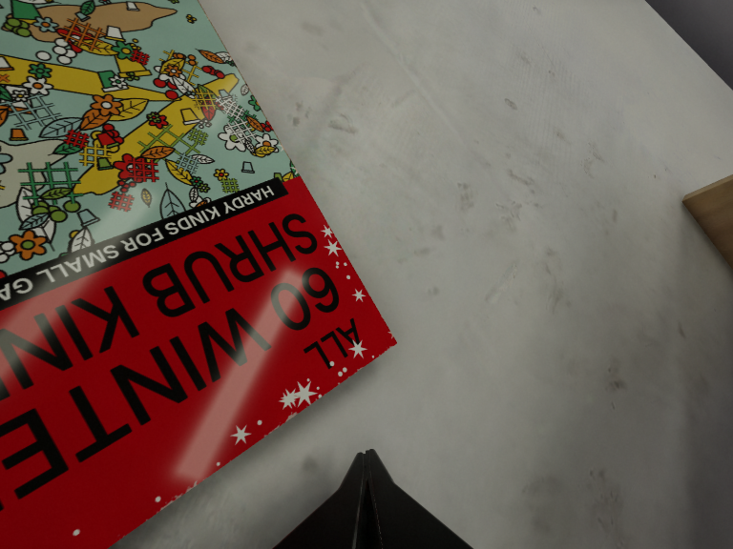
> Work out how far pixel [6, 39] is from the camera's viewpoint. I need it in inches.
4.5 in
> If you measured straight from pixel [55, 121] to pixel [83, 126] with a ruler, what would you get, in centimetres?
0.7 cm
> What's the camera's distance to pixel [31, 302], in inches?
3.8 in
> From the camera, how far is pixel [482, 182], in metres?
0.233 m
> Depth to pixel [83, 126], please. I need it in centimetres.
11.8 cm
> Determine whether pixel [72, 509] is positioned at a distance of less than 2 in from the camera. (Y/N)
N
